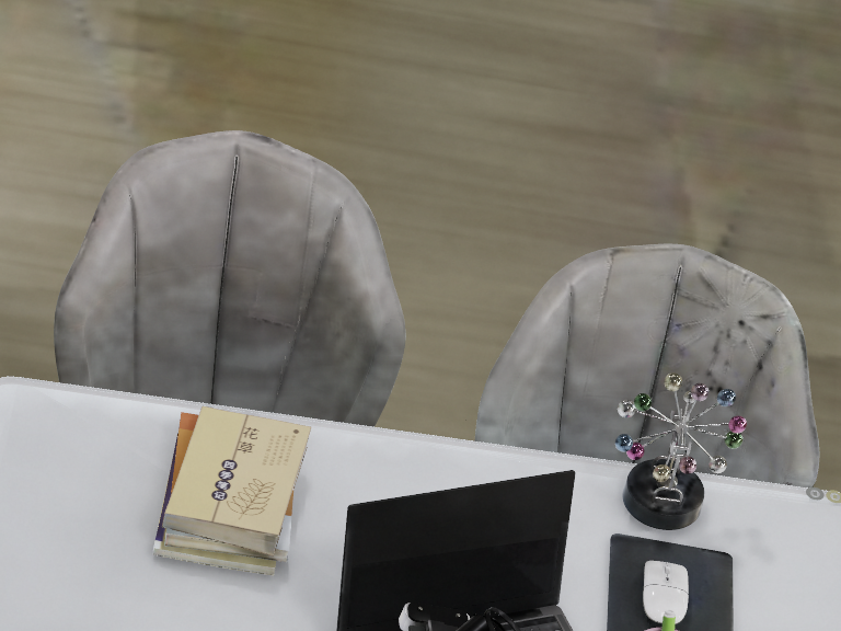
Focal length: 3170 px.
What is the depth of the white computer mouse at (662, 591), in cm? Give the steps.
True size ≈ 5.5 cm
Edges: (643, 591), (687, 593)
Apparent size = √((687 - 643)² + (593 - 591)²) = 44 px
Depth = focal length · true size / apparent size = 3170 · 5.5 / 44 = 396.2 cm
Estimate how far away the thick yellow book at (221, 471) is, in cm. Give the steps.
True size ≈ 14.2 cm
Edges: (183, 460), (291, 493)
Apparent size = √((291 - 183)² + (493 - 460)²) = 113 px
Depth = focal length · true size / apparent size = 3170 · 14.2 / 113 = 398.4 cm
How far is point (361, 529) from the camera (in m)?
3.706
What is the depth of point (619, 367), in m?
4.270
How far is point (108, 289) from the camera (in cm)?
421.8
